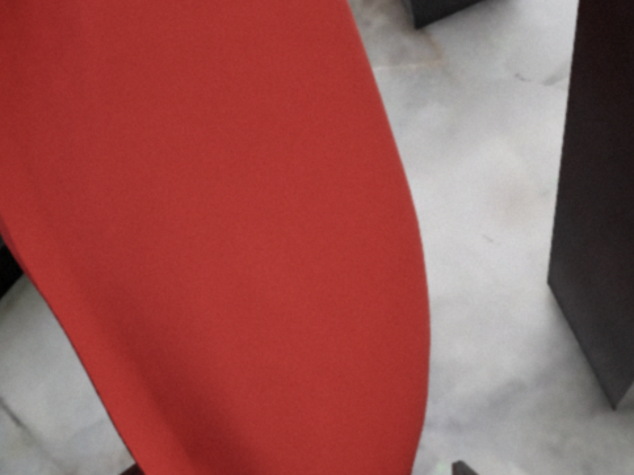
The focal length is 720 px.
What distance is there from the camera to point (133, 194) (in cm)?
13.3

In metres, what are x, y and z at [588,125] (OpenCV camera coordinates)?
(0.158, -0.065, 0.419)

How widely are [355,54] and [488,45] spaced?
739mm

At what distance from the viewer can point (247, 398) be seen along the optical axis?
0.449ft

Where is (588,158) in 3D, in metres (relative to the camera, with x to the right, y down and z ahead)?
(0.167, -0.049, 0.443)

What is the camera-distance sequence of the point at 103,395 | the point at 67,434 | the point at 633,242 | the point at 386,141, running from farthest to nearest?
the point at 67,434, the point at 633,242, the point at 386,141, the point at 103,395

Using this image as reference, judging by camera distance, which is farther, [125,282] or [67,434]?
[67,434]

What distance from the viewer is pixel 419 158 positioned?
821 mm

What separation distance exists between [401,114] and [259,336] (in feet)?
2.421

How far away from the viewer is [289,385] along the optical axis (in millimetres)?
140

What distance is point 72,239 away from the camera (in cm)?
13.4

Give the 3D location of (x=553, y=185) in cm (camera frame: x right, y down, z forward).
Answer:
(25.2, -5.5, 76.6)

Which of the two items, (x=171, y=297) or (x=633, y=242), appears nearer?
(x=171, y=297)

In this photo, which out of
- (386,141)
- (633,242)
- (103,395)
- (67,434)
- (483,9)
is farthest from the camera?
(483,9)

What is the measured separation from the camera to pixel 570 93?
1.408ft

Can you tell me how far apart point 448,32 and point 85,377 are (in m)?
0.591

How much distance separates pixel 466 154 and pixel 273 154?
689 mm

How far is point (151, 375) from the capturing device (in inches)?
5.39

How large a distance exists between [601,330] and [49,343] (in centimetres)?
61.0

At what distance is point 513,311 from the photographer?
72.2 centimetres

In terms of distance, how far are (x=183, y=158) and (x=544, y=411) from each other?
619mm

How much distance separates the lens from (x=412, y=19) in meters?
0.879

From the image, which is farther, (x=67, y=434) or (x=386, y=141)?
(x=67, y=434)
